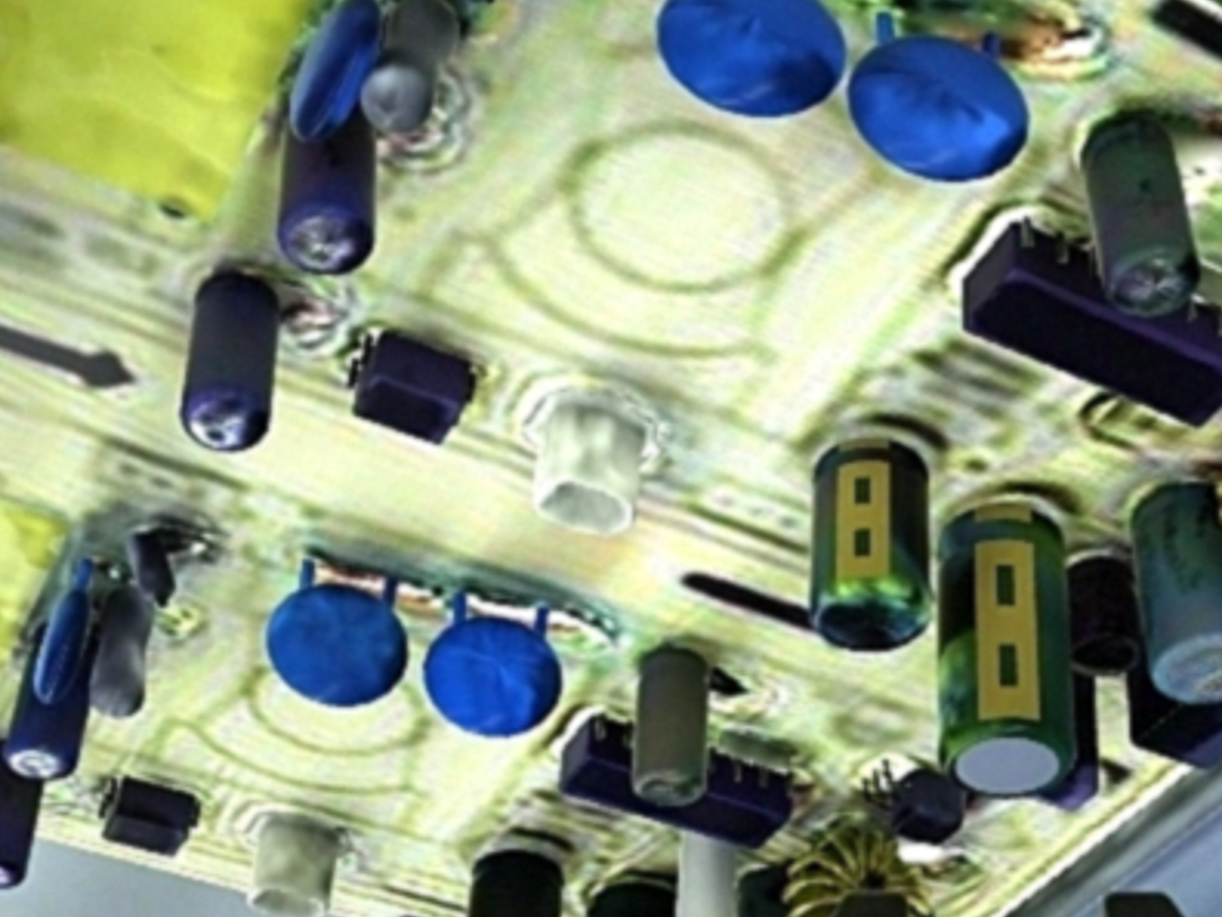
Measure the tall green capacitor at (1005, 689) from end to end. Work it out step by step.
Actual size ≈ 2.1 cm
Edge pixels: (1001, 503), (1008, 799)
Size in the image = √((1008 − 1001)² + (799 − 503)²) = 296 px
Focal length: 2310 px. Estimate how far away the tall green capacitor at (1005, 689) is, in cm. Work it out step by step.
Distance = focal length × actual size / size in the image = 2310 × 2.1 / 296 = 16.4 cm
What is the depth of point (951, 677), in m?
0.16
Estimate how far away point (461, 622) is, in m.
0.17
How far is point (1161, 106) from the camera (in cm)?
13.8
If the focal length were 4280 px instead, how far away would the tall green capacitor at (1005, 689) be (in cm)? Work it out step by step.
Distance = focal length × actual size / size in the image = 4280 × 2.1 / 296 = 30.4 cm
